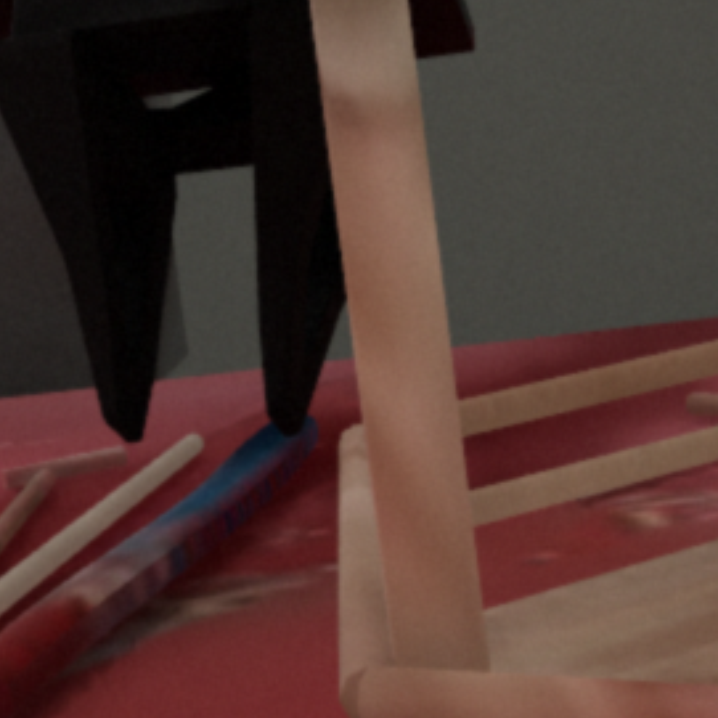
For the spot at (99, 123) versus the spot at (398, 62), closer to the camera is the spot at (398, 62).
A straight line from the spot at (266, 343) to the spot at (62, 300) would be 20 inches long.
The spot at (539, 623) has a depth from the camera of 9 inches.
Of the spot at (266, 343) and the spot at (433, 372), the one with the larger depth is the spot at (266, 343).
